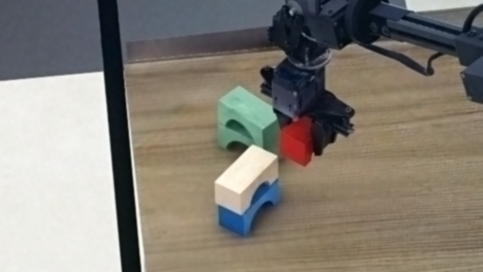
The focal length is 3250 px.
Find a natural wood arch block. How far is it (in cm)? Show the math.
Location: (256, 165)
Edges: (221, 205), (272, 153)
Span in the image = √((272 - 221)² + (205 - 153)²) = 73 px
Physical span ≈ 7.0 cm
Depth = focal length · physical span / span in the image = 3250 · 7.0 / 73 = 311.6 cm
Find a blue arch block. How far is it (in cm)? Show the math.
Location: (269, 194)
Edges: (220, 225), (278, 197)
Span in the image = √((278 - 220)² + (225 - 197)²) = 64 px
Physical span ≈ 6.4 cm
Depth = focal length · physical span / span in the image = 3250 · 6.4 / 64 = 325.0 cm
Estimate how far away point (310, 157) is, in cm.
300.9
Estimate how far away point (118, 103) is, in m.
3.242
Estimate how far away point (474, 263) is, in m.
3.016
